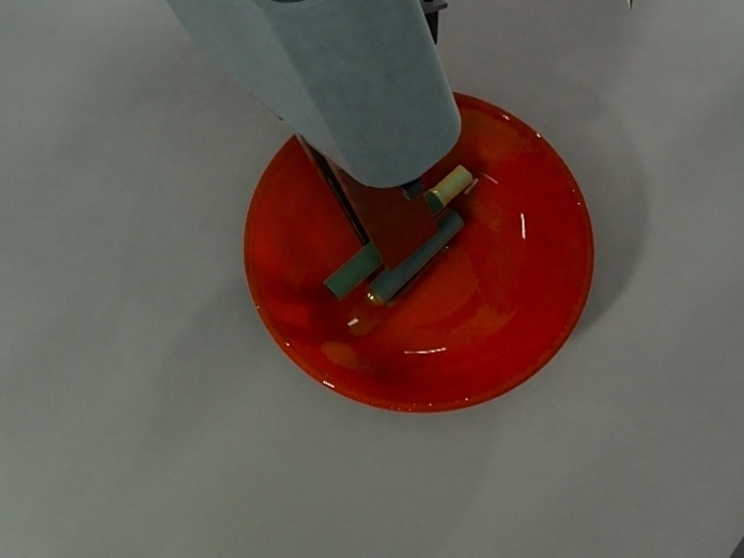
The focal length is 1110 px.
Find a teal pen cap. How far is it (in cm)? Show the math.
Location: (408, 267)
Edges: (370, 305), (460, 217)
Size in pixels = sqrt((460 - 370)**2 + (305 - 217)**2) = 126 px
Actual size ~ 6.0 cm
Distance = focal length * actual size / size in pixels = 1110 * 6.0 / 126 = 52.9 cm
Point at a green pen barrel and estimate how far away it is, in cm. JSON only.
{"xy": [338, 284], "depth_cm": 49.7}
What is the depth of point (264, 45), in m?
0.356
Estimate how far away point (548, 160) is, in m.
0.507
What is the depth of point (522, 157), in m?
0.517
